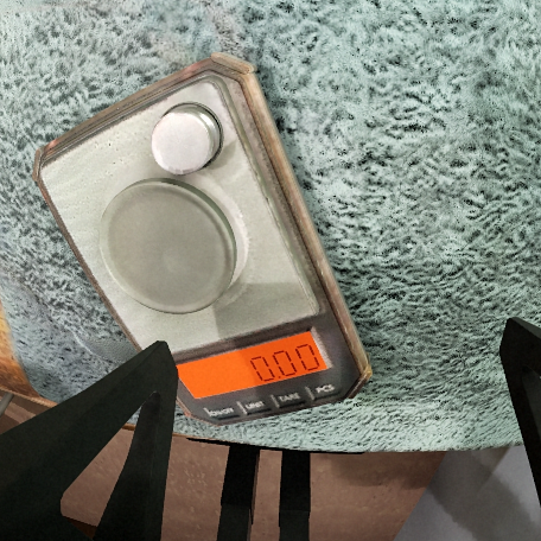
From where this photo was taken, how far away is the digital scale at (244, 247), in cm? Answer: 12.3 cm
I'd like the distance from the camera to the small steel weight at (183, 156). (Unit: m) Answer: 0.099 m
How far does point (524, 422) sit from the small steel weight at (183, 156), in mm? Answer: 115 mm
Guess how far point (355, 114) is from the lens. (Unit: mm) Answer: 116 mm
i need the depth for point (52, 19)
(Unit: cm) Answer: 10.8 cm
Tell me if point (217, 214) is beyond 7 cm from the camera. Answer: yes
